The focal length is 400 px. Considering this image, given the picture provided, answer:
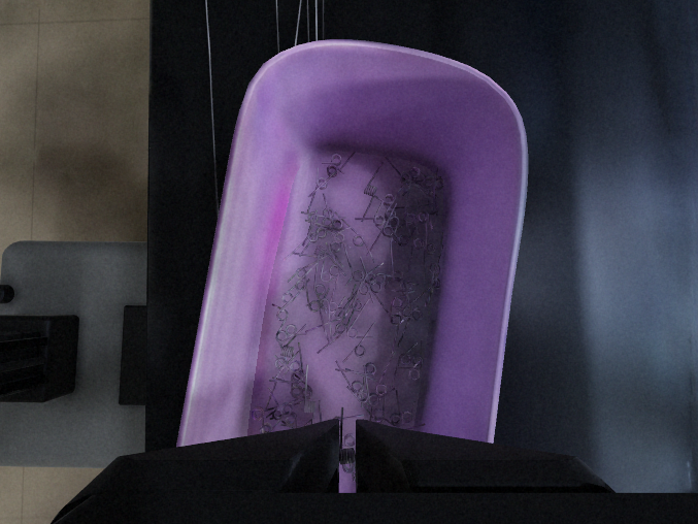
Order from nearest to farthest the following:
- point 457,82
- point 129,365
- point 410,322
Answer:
point 457,82 < point 410,322 < point 129,365

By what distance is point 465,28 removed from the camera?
0.156 metres

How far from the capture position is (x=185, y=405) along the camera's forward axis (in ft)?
0.294

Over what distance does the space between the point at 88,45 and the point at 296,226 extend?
1291 millimetres

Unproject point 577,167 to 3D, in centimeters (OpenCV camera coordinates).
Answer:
(8.5, -3.5, 15.1)

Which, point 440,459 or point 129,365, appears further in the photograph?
point 129,365

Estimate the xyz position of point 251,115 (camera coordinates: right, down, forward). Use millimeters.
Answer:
(-24, -36, 98)

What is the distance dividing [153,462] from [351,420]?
0.109 metres

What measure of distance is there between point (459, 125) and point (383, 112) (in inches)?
0.91

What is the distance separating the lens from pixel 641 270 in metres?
0.147

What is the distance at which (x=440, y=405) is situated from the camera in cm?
12.4

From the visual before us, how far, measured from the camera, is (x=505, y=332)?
0.094 metres

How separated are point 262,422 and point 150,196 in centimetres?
9.2

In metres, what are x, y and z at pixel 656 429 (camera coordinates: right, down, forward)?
(0.108, 0.059, 0.141)

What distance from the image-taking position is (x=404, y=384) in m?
0.141

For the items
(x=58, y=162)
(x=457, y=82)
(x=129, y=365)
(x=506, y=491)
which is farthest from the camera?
(x=58, y=162)

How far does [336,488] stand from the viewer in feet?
0.307

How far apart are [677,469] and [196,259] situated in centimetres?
18.6

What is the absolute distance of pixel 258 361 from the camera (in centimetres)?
14.0

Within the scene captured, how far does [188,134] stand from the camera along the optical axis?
0.154m

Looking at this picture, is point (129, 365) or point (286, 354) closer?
point (286, 354)

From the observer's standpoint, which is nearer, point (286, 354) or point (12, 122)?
point (286, 354)
